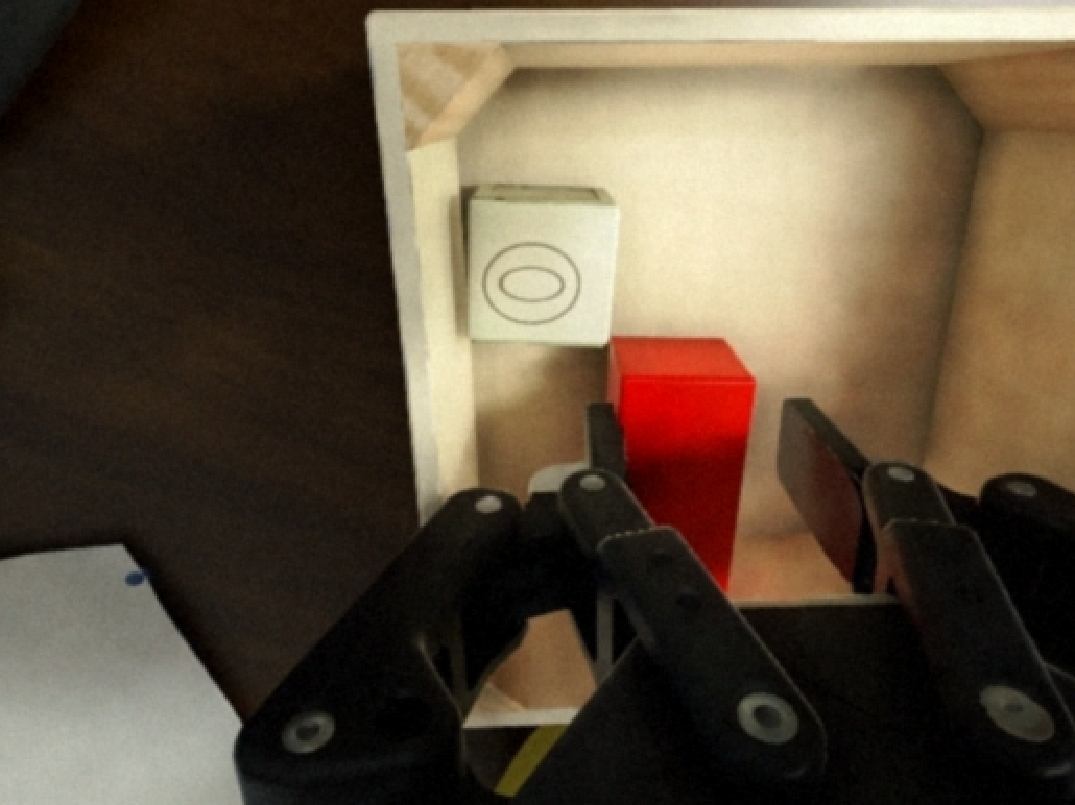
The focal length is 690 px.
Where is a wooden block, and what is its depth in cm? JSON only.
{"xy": [570, 259], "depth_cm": 13.7}
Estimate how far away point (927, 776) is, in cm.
7.0
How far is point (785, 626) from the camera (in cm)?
9.2
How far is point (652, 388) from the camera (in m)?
0.15
